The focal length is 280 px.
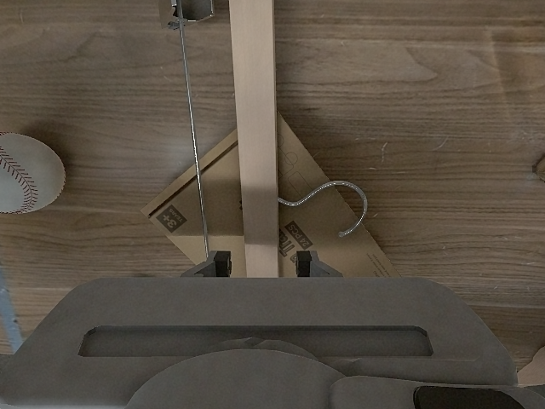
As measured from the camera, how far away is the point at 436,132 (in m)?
0.280

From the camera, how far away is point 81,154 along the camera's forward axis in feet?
0.943

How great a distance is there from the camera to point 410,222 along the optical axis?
0.314 meters

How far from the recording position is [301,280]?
5.98 inches

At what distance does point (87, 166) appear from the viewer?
0.957 ft

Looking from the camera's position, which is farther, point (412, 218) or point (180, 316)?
point (412, 218)

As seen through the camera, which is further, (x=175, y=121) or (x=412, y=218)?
(x=412, y=218)

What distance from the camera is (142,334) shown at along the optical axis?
0.120 m

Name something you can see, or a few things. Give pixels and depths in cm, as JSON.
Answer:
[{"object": "wooden hanger", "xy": [257, 129], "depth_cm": 20.3}]

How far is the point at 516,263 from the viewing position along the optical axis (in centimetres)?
33.2

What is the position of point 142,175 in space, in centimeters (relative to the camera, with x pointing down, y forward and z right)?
(-3.1, 29.5, -13.7)

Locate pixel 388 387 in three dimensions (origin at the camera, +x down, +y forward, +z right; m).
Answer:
(0.050, 0.077, 0.032)

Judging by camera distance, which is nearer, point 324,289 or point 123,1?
point 324,289

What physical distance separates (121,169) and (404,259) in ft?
1.085

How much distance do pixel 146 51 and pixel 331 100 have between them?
177mm

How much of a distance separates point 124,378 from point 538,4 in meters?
0.394

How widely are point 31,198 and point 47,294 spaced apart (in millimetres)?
169

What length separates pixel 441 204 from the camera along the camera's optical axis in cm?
30.7
